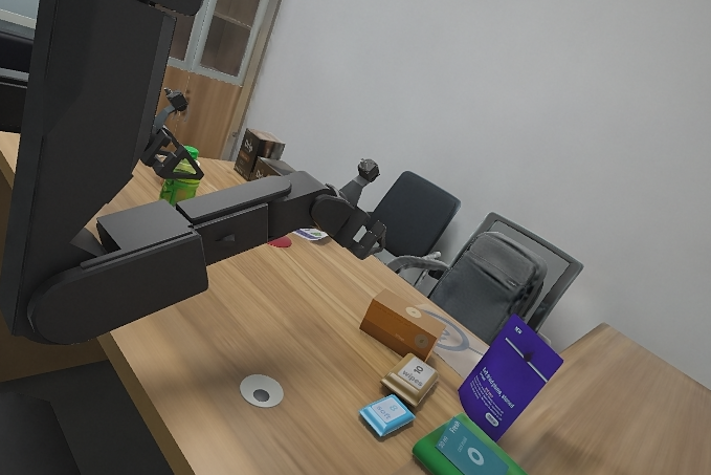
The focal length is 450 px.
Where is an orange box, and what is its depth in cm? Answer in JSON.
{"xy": [395, 324], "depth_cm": 90.1}
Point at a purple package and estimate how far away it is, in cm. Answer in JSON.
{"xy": [516, 365], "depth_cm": 78.9}
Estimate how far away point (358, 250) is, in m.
0.716
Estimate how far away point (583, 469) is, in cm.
82.1
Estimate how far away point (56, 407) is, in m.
1.354
